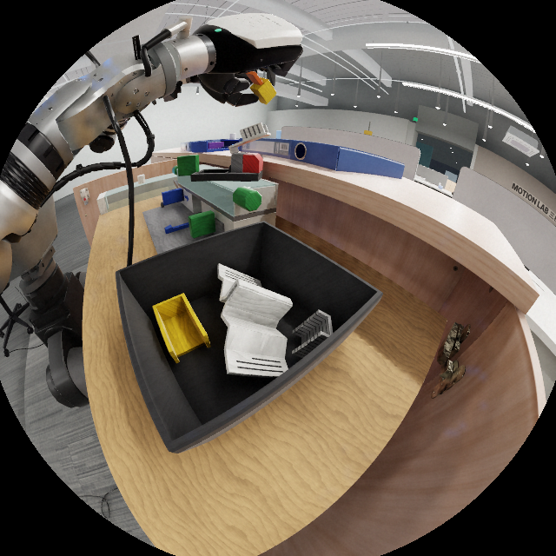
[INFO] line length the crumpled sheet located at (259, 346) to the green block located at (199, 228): 204 mm
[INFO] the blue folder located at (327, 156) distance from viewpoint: 243 mm
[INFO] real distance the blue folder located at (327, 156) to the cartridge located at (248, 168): 110 mm
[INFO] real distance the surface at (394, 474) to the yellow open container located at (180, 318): 272 mm
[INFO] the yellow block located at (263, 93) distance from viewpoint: 247 mm
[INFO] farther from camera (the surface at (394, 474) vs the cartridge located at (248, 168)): the cartridge located at (248, 168)
